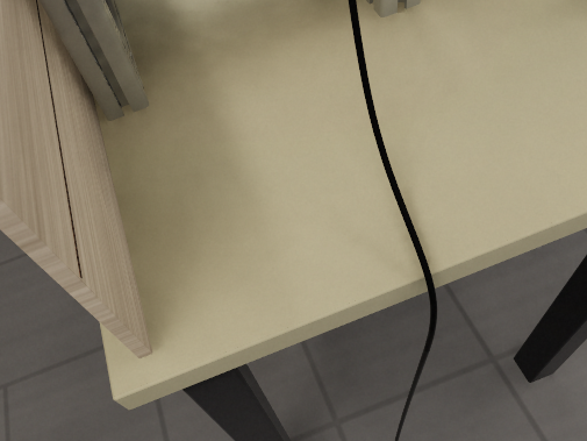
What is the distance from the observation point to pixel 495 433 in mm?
973

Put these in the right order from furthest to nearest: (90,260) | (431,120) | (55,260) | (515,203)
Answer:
1. (431,120)
2. (515,203)
3. (90,260)
4. (55,260)

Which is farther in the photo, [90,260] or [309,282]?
[309,282]

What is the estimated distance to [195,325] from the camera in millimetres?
355

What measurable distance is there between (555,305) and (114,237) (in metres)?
0.67

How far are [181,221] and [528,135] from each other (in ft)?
0.85

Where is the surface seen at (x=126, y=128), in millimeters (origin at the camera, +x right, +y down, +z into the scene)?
(-147, -81, 455)

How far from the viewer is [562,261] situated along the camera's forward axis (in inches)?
44.11

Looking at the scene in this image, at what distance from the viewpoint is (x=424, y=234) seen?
373mm

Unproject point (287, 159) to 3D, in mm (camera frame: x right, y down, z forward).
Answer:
(-6, -48, 418)

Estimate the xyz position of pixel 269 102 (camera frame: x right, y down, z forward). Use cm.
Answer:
(-2.2, -10.0, 45.2)

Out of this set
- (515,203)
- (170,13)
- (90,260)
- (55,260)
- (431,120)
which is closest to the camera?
(55,260)

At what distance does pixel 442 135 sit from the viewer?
0.41 metres

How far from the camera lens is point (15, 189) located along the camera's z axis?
0.21 meters

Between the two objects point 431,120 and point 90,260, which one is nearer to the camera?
point 90,260

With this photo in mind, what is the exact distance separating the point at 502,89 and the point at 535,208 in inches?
4.32

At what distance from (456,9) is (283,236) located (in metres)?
0.27

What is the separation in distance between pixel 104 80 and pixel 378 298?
0.27 metres

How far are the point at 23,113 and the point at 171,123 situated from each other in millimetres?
200

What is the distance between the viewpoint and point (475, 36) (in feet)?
1.52

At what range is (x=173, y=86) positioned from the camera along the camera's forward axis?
18.72 inches

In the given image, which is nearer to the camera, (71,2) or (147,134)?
(71,2)

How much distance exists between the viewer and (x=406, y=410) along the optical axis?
58.8cm
